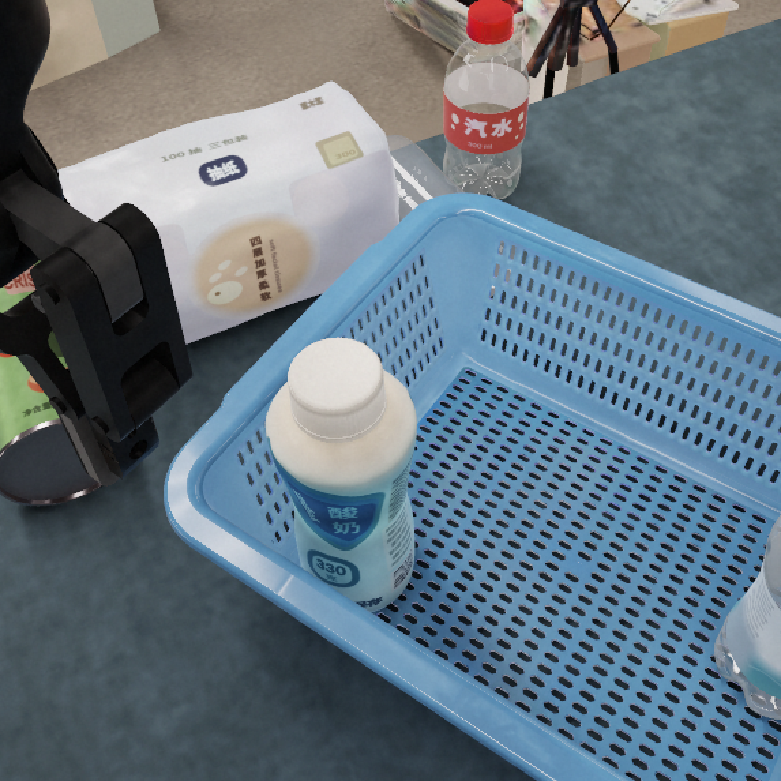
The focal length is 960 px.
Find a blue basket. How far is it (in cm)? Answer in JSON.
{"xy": [460, 293], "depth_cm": 58.5}
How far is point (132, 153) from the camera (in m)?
0.57
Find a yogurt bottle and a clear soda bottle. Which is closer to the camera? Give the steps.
Yogurt bottle: at (365, 547), depth ≈ 44.3 cm
Clear soda bottle: at (479, 136), depth ≈ 65.2 cm
Depths: 44.3 < 65.2
Answer: yogurt bottle
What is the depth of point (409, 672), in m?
0.38
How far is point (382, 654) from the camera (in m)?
0.39
